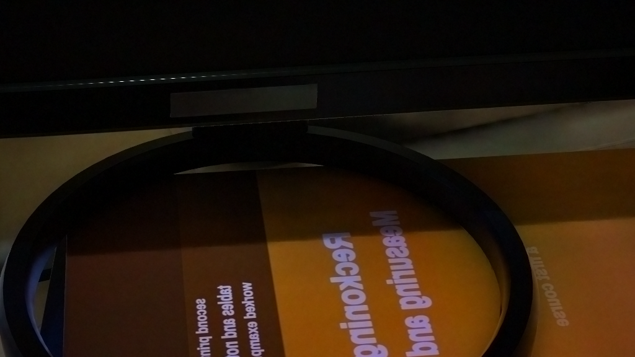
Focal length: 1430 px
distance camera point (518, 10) Around 479 millimetres
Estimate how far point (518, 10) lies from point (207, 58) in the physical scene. Around 106 millimetres
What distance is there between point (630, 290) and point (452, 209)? Around 80 millimetres
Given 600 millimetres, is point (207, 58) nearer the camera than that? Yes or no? Yes
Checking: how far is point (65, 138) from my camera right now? Around 759 millimetres
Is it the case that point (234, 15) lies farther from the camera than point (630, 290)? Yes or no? No
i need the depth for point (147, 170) Around 601 millimetres
